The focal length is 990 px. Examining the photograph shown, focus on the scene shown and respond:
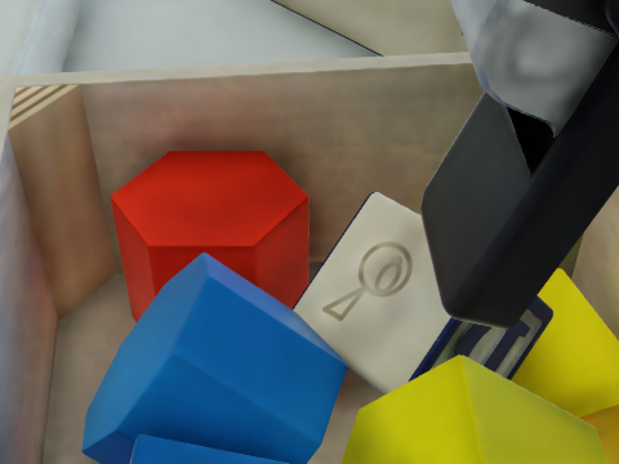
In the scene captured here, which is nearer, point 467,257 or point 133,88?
point 467,257

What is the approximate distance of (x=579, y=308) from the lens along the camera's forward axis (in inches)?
7.93

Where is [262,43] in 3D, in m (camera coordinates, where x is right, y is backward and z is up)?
(-0.015, -0.324, 0.062)

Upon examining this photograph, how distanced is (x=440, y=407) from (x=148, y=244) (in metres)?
0.078

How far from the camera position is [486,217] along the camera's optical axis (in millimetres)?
105

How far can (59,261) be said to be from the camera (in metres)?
0.224

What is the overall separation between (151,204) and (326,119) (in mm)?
43

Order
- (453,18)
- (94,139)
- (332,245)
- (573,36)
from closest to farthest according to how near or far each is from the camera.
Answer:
(573,36) < (94,139) < (332,245) < (453,18)

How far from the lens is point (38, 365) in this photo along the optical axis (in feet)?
0.683

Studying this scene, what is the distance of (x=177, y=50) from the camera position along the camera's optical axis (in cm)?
32.1

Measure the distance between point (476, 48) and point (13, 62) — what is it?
0.205 m

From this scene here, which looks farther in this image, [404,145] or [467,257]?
[404,145]

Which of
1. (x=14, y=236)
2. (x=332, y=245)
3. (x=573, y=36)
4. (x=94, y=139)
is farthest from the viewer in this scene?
(x=332, y=245)

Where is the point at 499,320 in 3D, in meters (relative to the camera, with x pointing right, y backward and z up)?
(0.021, -0.108, -0.010)

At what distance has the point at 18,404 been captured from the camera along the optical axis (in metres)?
0.189

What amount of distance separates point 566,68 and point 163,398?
3.49 inches

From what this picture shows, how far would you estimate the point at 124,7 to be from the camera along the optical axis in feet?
1.113

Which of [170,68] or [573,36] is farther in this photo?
[170,68]

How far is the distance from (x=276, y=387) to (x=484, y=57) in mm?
85

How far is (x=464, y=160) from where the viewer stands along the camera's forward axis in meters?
0.113

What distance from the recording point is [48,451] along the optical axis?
0.684ft

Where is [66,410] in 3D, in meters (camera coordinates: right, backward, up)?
(-0.053, -0.216, -0.039)

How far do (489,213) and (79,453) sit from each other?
0.133 m
